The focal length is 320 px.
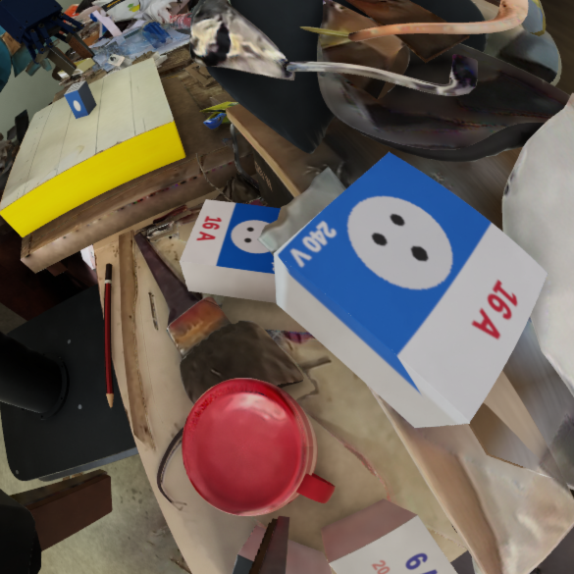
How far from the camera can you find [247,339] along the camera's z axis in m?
0.238

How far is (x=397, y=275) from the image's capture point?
0.092m

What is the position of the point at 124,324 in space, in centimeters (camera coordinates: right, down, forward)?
(-16.1, 3.6, 28.3)

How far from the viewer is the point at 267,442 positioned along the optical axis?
165mm

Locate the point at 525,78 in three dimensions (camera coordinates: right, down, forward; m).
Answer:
(0.117, -0.102, 0.100)

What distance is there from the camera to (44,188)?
28.2 centimetres

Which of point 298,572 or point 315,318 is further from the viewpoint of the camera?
point 298,572

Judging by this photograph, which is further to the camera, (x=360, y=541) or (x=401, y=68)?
(x=360, y=541)

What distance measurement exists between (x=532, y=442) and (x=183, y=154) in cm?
41.0

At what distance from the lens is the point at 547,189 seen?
89mm

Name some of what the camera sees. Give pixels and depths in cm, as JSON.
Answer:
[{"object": "white carton", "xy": [400, 562], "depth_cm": 11.8}, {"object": "large socket carton", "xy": [424, 287], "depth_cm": 9.0}, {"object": "paint brush", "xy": [218, 350], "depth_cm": 23.1}, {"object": "white yellow slab", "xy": [120, 136], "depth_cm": 29.9}, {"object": "red container", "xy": [263, 468], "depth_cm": 15.9}]

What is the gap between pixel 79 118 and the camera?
0.345 metres

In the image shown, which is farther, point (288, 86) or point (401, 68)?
point (288, 86)

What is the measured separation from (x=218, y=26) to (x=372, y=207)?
108 millimetres

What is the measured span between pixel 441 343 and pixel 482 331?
1.5 centimetres

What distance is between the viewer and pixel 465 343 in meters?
0.081

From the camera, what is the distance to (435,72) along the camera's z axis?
118 mm
